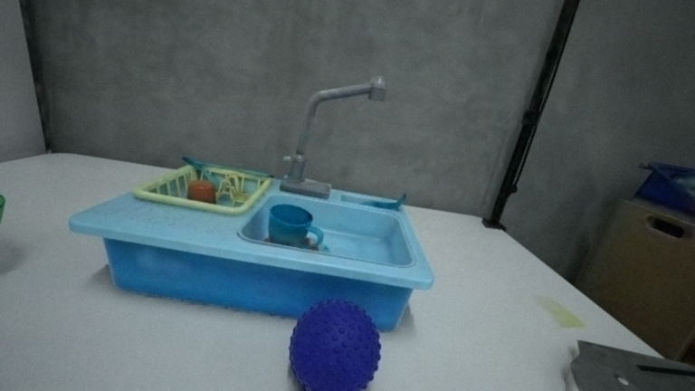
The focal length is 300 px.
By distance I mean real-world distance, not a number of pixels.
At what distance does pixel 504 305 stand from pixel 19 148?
1.08 m

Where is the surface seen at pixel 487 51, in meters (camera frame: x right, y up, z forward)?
(0.352, 0.363, 0.767)

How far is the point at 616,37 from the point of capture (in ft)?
2.87

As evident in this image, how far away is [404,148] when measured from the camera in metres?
0.84

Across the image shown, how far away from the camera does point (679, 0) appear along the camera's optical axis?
2.796ft

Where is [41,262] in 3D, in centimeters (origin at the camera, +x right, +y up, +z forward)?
(-39.0, -8.5, 38.8)

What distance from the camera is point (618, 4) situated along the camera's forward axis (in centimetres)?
84.7

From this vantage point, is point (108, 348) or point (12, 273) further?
point (12, 273)

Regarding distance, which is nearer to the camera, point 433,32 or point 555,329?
point 555,329

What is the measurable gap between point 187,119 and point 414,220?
64.4 centimetres

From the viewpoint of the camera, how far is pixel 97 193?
0.61 metres

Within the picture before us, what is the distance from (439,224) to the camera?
782mm

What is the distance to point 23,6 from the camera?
671 mm

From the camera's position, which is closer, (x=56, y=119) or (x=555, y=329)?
(x=555, y=329)

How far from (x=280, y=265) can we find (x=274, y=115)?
1.894 ft

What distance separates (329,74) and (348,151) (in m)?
0.20

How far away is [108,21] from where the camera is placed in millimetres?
727
